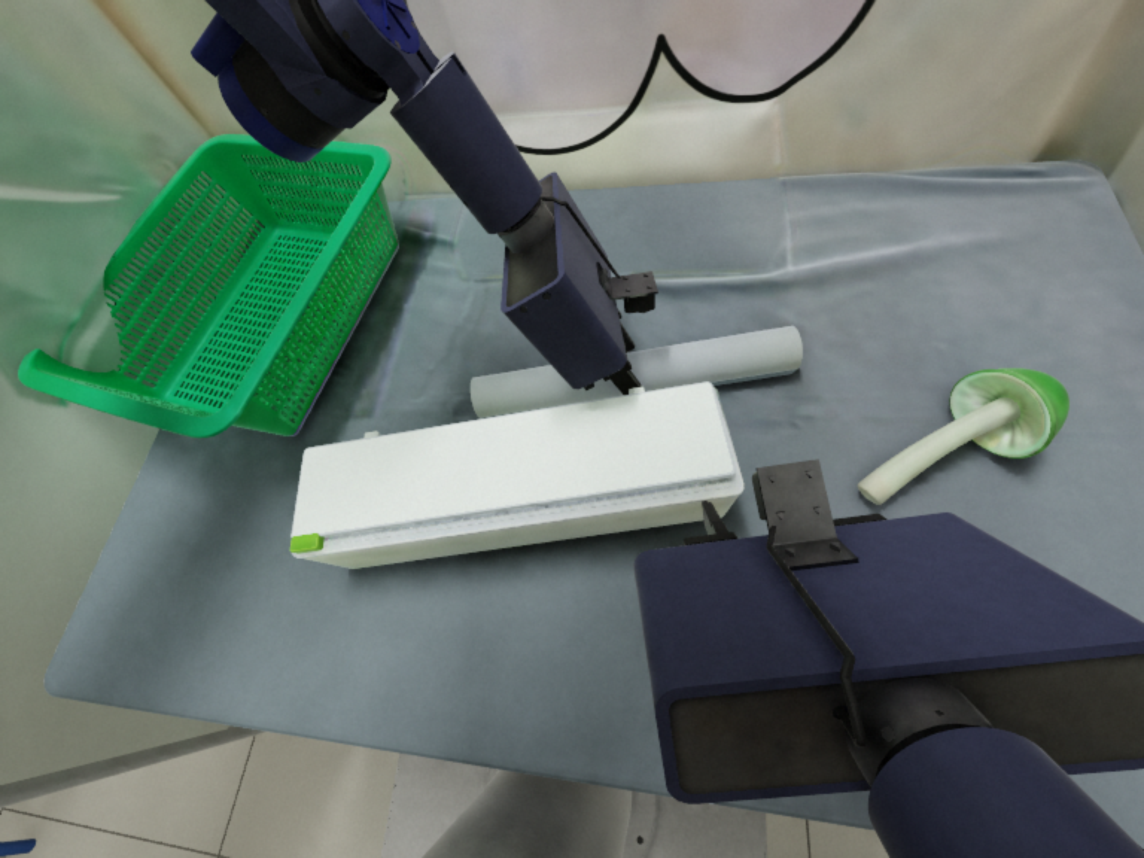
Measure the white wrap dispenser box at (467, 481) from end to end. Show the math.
Physical size ≈ 33.6 cm
Edges: (295, 506), (732, 445)
Apparent size = sqrt((732 - 295)^2 + (506 - 445)^2) = 441 px
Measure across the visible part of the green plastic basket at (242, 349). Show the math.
Physical size ≈ 25.4 cm
Edges: (132, 227), (346, 343)
Apparent size = sqrt((346 - 132)^2 + (343 - 227)^2) = 243 px
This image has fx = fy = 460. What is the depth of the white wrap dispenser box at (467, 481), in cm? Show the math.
Depth = focal length * physical size / apparent size = 460 * 33.6 / 441 = 35.0 cm
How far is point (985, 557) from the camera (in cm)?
17.2
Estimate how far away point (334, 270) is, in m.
0.456
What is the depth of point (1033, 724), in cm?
13.6
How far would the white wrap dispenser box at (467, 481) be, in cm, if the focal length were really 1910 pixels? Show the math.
Depth = focal length * physical size / apparent size = 1910 * 33.6 / 441 = 145.5 cm
